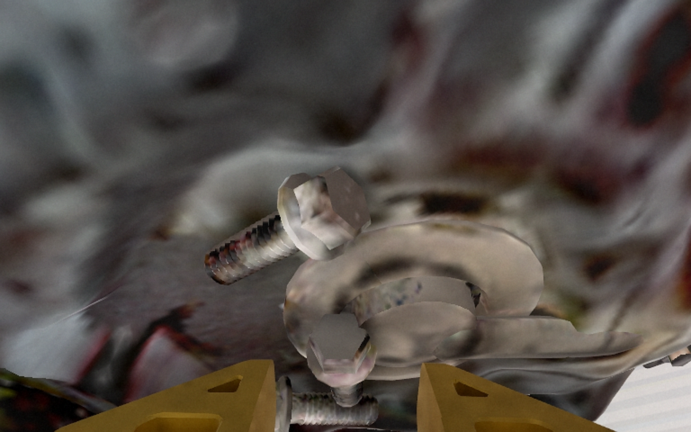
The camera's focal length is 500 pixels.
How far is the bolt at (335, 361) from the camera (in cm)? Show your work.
Physical size: about 1.2 cm
Edge pixels: (314, 375), (370, 340)
Size in the image = sqrt((370 - 314)^2 + (375 - 340)^2) = 66 px
Depth = focal length * physical size / size in the image = 500 * 1.2 / 66 = 9.1 cm
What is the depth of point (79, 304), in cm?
8.4
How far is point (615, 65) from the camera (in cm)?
7.2
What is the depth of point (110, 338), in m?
0.10
